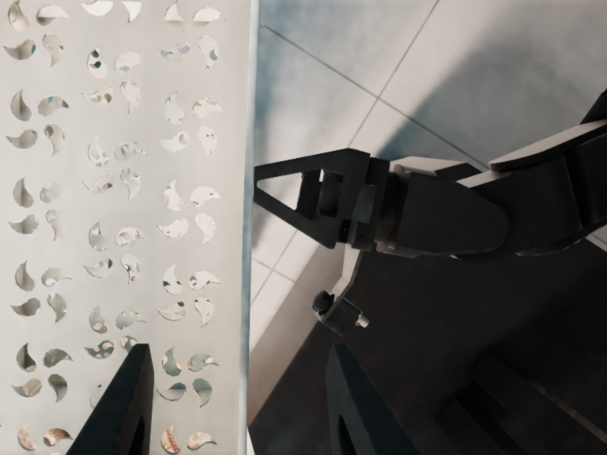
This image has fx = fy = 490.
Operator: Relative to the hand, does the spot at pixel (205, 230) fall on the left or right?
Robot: Left
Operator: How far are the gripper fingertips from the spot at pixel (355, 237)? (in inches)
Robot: 9.3in
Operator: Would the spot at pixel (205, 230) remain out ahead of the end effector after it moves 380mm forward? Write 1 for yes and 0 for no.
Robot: 0
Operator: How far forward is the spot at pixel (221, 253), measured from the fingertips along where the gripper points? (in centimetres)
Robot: 4.7cm
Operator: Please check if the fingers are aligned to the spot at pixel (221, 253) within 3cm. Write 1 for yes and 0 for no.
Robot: 1
